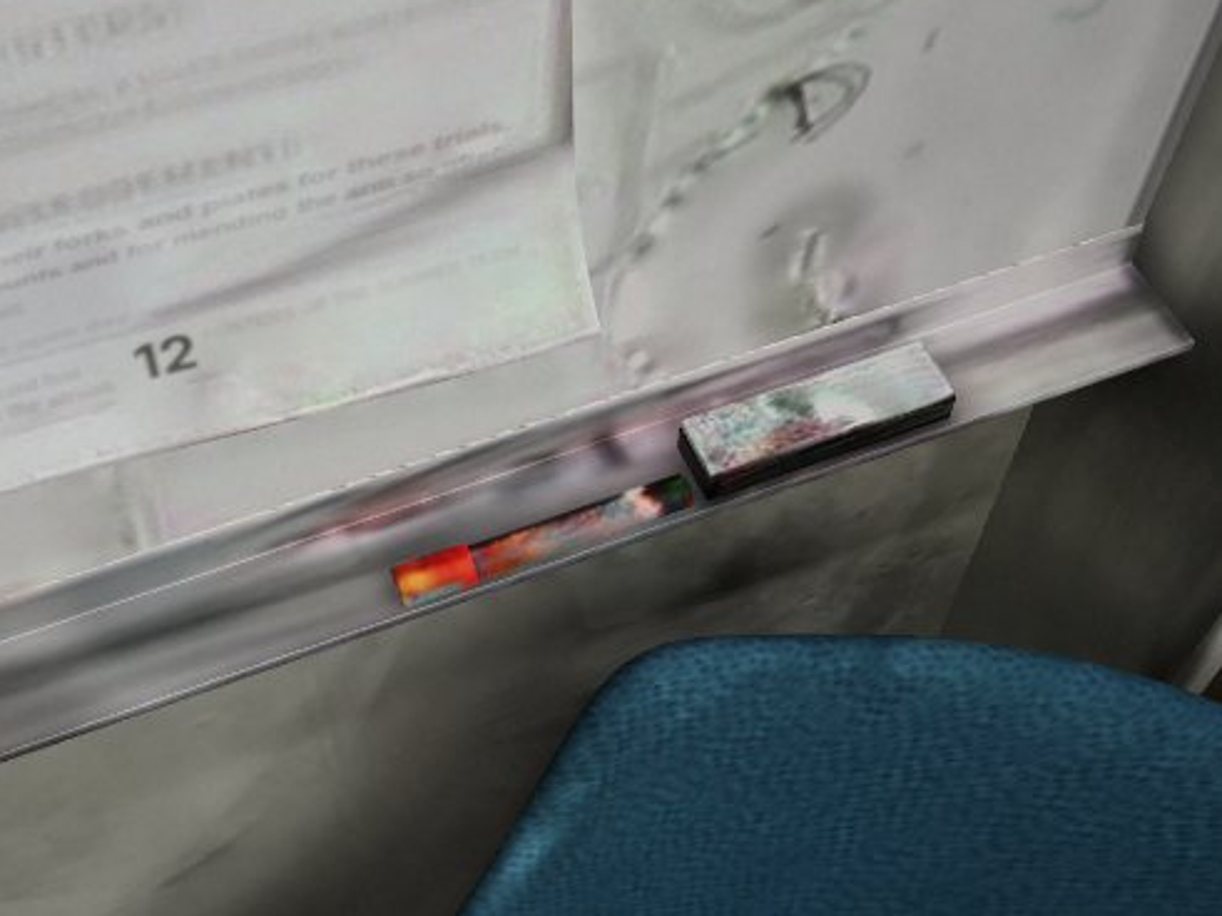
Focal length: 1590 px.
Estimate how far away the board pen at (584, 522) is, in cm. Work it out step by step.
Real span ≈ 14.5 cm
Opposite edges: (395, 588), (689, 486)
Span in pixels = √((689 - 395)² + (588 - 486)²) = 311 px
Depth = focal length × real span / span in pixels = 1590 × 14.5 / 311 = 74.1 cm
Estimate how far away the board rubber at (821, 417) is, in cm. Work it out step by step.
Real span ≈ 13.3 cm
Opposite edges: (686, 463), (947, 376)
Span in pixels = √((947 - 686)² + (463 - 376)²) = 275 px
Depth = focal length × real span / span in pixels = 1590 × 13.3 / 275 = 76.9 cm
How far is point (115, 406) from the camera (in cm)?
57.9
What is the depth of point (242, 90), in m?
0.494
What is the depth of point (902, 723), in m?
0.745
